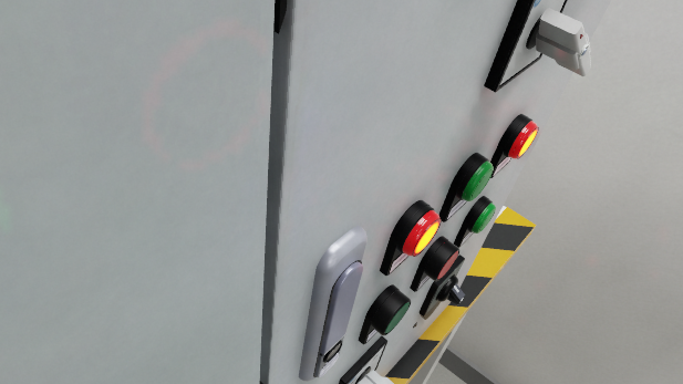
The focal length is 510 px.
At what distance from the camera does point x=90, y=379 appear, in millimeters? 130
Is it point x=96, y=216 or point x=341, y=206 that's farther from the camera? point x=341, y=206
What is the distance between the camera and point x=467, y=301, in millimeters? 633
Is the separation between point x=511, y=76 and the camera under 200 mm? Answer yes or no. No.
